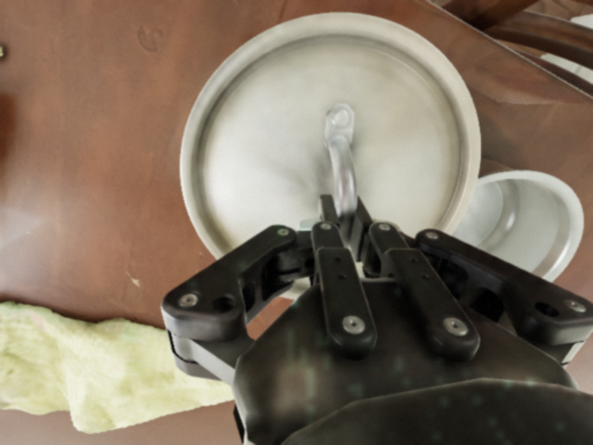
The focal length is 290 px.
From the look of it, the surface at (145, 443) is 53.8 centimeters from the camera.
The camera sees the surface at (95, 234) at a depth of 33.3 centimeters.
Along the camera's viewing axis, the surface at (256, 403) is 6.1 centimeters out.
Comparing how far the surface at (469, 136) and the surface at (18, 267) are from the camera, the nearer is the surface at (469, 136).
The surface at (108, 208) has a depth from the camera of 31.9 centimeters.
Looking through the camera, the surface at (115, 201) is about 31.6 centimeters away.
